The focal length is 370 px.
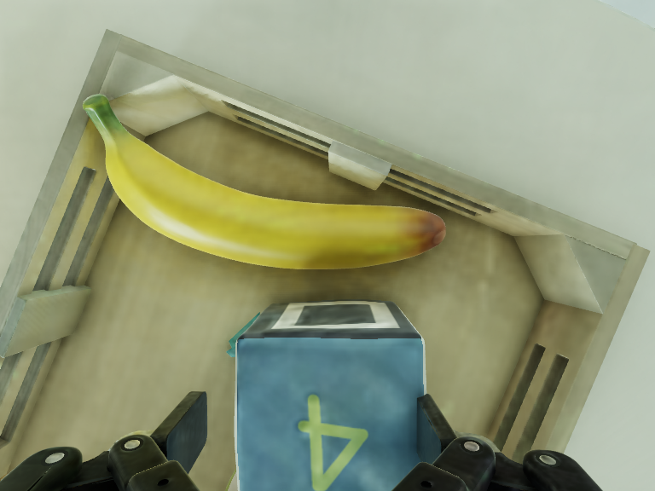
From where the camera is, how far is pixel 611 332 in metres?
0.173

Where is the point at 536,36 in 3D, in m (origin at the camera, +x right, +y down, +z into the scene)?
(0.129, -0.130, 0.227)

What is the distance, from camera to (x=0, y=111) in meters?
0.232

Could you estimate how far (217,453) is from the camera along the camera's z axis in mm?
226

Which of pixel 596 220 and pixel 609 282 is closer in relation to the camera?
pixel 609 282

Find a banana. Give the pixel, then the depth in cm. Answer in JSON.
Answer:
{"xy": [368, 243], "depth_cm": 18.5}

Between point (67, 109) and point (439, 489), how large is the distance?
0.917 ft

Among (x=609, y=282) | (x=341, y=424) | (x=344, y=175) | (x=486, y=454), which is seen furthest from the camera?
(x=344, y=175)

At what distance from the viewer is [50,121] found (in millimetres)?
232

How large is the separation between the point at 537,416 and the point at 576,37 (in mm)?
225

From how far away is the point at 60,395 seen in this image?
227 millimetres

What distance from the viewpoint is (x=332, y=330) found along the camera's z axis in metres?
0.155

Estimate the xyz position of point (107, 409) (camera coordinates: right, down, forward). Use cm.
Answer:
(-13.6, 10.2, 22.6)

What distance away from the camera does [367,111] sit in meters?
0.228

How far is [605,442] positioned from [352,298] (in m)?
0.182

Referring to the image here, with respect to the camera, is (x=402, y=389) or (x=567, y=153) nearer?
(x=402, y=389)

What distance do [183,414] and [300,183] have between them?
140mm

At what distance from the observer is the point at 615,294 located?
173 mm
